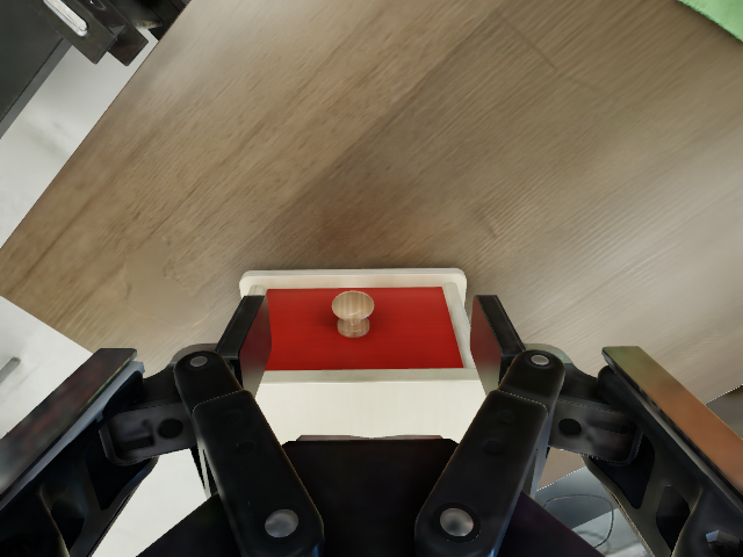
TCP line-up move for pixel <685, 140>	18.1 centimetres right, 4.0 centimetres up
pixel <85, 283> forward distance from tips along the gripper's pointing direction	14.1 centimetres
pixel <685, 140> distance along gripper axis	13.3 centimetres
viewer distance to pixel <108, 275>	31.7 centimetres
